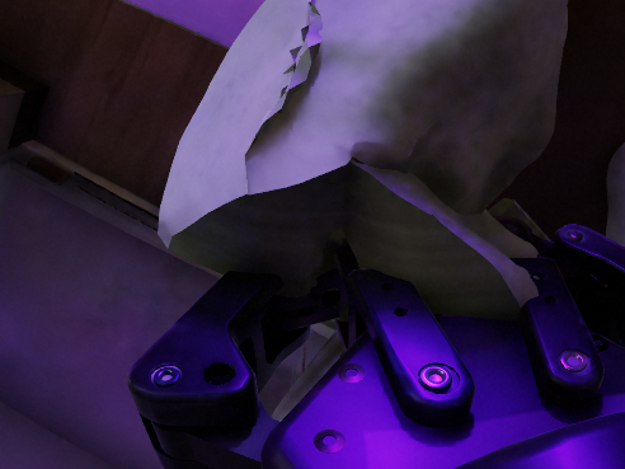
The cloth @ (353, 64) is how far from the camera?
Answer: Along the camera's viewing axis, the cloth @ (353, 64) is 0.095 m out.
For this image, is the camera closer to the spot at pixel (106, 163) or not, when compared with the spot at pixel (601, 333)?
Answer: no
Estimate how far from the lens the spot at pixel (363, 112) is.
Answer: The spot at pixel (363, 112) has a depth from the camera of 0.092 m.
